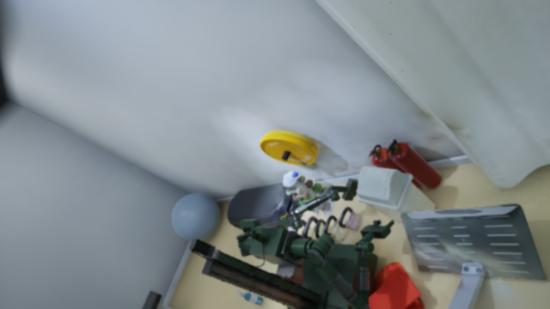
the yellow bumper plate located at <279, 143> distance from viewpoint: 2.33 m
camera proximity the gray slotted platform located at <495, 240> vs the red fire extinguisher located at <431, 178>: the gray slotted platform
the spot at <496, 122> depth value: 1.52 m
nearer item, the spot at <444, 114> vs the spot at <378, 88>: the spot at <444, 114>
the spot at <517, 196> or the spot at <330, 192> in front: the spot at <517, 196>
